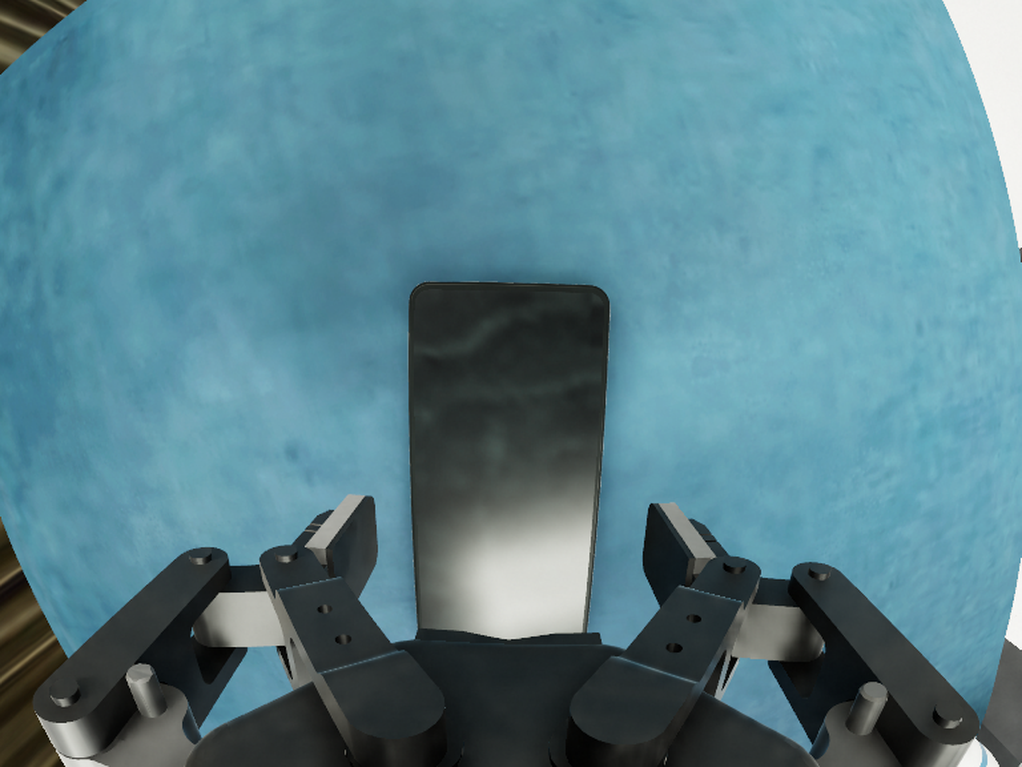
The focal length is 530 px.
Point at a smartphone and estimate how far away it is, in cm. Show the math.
Location: (540, 466)
Opposite edges: (409, 458), (602, 462)
Apparent size = √((602 - 409)² + (462 - 458)²) = 193 px
True size ≈ 7.1 cm
Distance from the camera = focal length × true size / apparent size = 530 × 7.1 / 193 = 19.5 cm
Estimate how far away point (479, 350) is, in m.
0.19
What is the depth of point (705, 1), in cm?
17.1
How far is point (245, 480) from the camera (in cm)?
20.3
